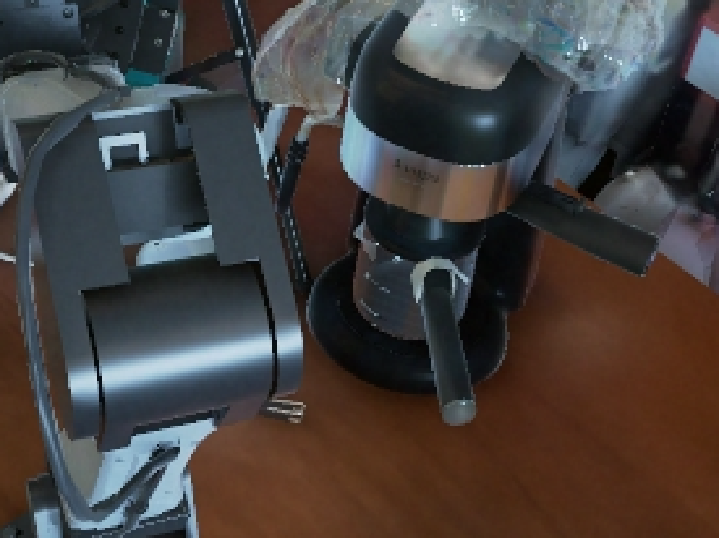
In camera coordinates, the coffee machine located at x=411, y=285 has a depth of 0.959 m.
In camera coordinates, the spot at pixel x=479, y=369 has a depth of 1.006 m.
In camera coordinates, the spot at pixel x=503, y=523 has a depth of 0.932 m.
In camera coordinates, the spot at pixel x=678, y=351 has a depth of 1.066 m.
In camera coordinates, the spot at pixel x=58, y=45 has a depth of 0.761 m.
